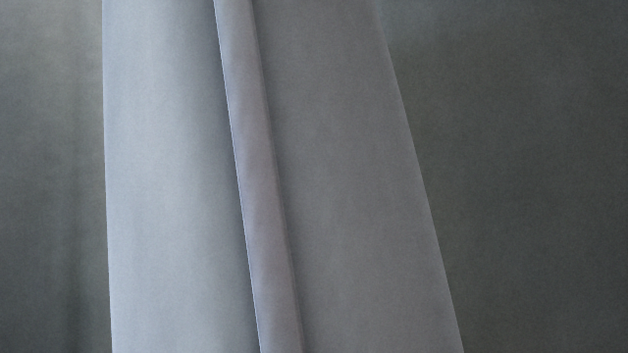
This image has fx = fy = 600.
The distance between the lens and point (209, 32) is 0.098 m.
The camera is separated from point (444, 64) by 0.403 m.
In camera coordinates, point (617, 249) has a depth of 0.306 m.
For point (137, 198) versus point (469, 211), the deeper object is point (469, 211).
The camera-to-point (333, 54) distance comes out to 0.106 m.
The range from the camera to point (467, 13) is 0.389 m.
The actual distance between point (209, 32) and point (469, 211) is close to 0.309 m.
